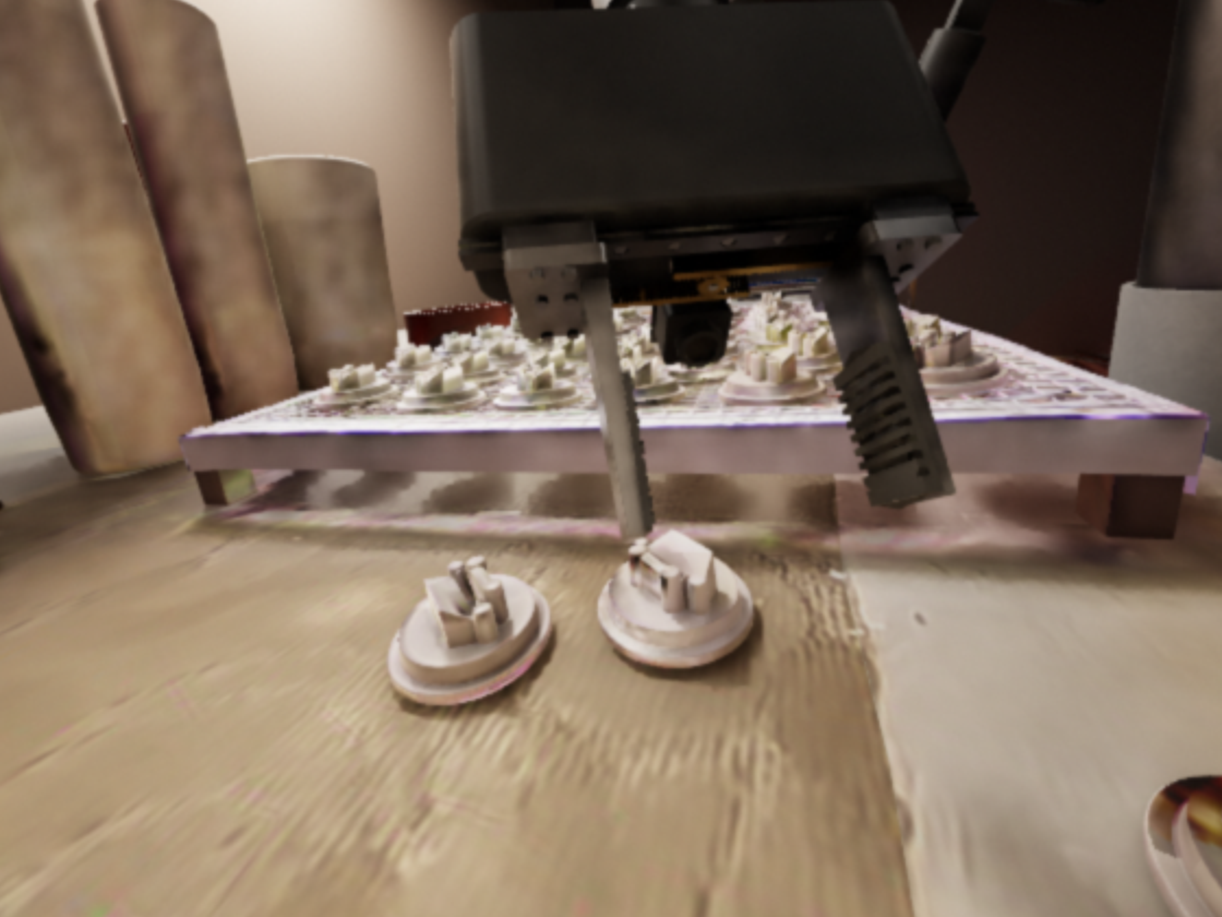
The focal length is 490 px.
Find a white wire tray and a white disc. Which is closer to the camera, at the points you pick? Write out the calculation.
White wire tray: at (1022, 435), depth ≈ 22.7 cm
White disc: at (745, 387), depth ≈ 29.7 cm
Depths: 22.7 < 29.7
Closer to the camera: white wire tray
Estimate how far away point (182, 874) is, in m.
0.133
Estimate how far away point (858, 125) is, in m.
0.137
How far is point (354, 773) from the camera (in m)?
0.157
